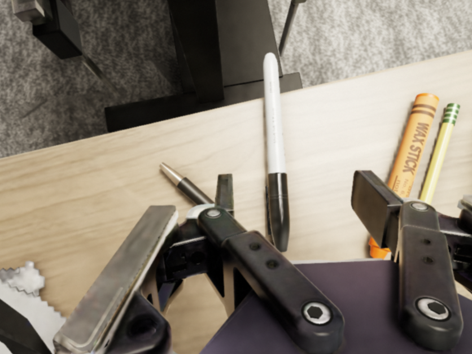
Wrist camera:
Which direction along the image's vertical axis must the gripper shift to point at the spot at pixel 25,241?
down
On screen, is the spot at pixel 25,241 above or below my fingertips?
below
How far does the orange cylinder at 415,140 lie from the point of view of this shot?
217 mm
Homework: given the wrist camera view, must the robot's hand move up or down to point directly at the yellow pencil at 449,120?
up
